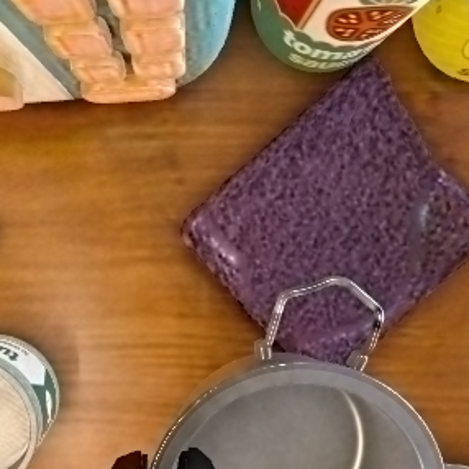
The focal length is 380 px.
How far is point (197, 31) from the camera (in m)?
0.114
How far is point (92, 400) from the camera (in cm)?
19.5
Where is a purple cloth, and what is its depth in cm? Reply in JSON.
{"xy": [366, 227], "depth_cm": 17.4}
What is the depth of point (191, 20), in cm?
10.6
